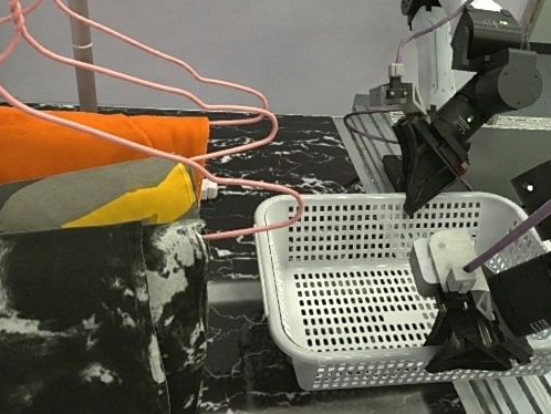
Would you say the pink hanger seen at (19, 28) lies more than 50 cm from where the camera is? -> No.
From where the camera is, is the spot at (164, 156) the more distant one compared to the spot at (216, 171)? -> No.
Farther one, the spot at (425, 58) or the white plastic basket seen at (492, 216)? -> spot at (425, 58)
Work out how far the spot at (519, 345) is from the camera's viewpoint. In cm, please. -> 46.5
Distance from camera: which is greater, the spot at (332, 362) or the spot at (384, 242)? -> spot at (384, 242)
